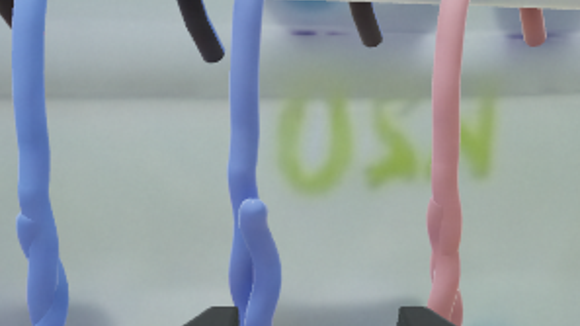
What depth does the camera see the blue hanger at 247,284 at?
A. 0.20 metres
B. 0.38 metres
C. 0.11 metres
A.
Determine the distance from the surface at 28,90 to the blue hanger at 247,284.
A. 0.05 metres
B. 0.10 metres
A.
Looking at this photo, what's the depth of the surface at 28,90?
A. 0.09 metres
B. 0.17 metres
B.
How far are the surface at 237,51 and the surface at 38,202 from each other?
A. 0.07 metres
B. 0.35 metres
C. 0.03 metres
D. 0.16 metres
C.
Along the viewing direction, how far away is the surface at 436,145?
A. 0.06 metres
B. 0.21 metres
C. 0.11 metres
B.
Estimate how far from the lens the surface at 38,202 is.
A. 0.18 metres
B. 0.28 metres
A.
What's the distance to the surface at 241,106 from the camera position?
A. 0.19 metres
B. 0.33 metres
A.
